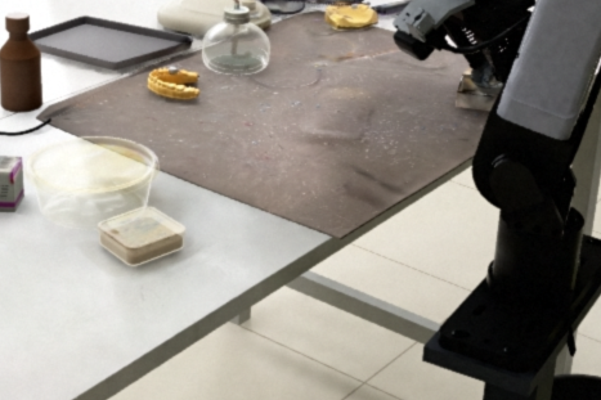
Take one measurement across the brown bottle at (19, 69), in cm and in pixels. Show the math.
Actual span ~ 9.8 cm
Opposite edges: (16, 11), (22, 113)
Apparent span = sqrt((22 - 16)**2 + (113 - 11)**2) = 102 px
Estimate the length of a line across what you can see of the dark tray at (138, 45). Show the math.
Actual span ~ 15.1 cm
Opposite edges: (37, 30), (165, 55)
Apparent span = sqrt((165 - 37)**2 + (55 - 30)**2) = 130 px
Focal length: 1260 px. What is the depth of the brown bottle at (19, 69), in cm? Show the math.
Distance = focal length * actual span / apparent span = 1260 * 9.8 / 102 = 121.1 cm
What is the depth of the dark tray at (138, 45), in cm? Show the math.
Distance = focal length * actual span / apparent span = 1260 * 15.1 / 130 = 146.4 cm
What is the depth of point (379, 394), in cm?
215.4
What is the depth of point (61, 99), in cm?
125.6
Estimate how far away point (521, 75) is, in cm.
85.6
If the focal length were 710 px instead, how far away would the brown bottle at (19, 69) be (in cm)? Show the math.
Distance = focal length * actual span / apparent span = 710 * 9.8 / 102 = 68.2 cm
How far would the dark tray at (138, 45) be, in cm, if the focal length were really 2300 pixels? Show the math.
Distance = focal length * actual span / apparent span = 2300 * 15.1 / 130 = 267.2 cm
